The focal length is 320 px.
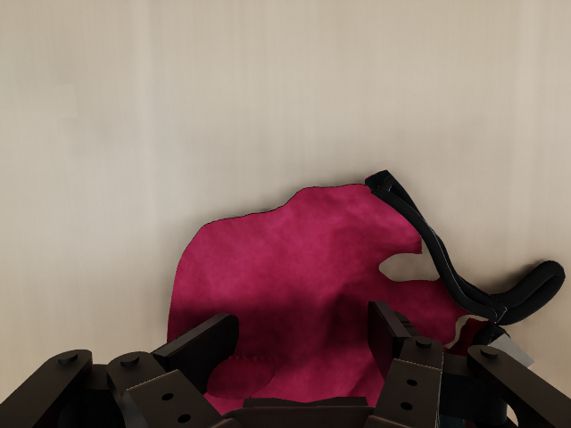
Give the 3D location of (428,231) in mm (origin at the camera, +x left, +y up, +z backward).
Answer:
(-59, -7, -129)

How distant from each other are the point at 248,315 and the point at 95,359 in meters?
0.096

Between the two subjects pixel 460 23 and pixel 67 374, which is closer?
pixel 67 374

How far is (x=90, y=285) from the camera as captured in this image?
0.170 m

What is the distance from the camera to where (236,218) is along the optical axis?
0.147 meters

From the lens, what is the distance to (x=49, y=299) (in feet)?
0.562

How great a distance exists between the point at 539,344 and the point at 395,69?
0.530 feet

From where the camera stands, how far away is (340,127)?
156 millimetres

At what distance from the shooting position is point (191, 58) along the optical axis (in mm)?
155

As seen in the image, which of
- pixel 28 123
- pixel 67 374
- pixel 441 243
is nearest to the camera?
pixel 67 374

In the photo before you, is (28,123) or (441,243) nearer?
(441,243)

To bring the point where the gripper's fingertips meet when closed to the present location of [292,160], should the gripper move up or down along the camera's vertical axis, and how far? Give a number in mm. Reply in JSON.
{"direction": "up", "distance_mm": 76}

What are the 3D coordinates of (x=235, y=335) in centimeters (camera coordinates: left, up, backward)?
(2.0, -5.0, -13.4)

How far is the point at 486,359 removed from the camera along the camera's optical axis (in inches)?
3.68

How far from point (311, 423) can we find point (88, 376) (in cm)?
7.0

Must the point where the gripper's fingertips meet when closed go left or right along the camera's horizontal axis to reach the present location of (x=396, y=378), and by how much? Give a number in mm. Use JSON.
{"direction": "right", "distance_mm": 20}

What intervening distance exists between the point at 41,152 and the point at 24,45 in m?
0.049

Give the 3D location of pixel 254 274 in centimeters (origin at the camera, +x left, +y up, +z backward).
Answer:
(1.3, -2.6, -14.0)

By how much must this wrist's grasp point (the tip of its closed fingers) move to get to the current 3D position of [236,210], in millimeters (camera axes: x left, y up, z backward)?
(31, 51, -14)

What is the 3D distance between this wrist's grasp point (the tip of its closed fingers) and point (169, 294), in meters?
0.070

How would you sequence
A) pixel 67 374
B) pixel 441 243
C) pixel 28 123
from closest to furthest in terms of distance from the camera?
pixel 67 374 → pixel 441 243 → pixel 28 123

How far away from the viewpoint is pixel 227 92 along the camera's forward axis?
15.6cm

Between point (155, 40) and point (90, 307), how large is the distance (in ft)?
0.443

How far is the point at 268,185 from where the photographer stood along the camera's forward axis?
16.0 cm

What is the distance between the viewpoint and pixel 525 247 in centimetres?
15.9

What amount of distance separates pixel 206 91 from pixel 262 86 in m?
0.027
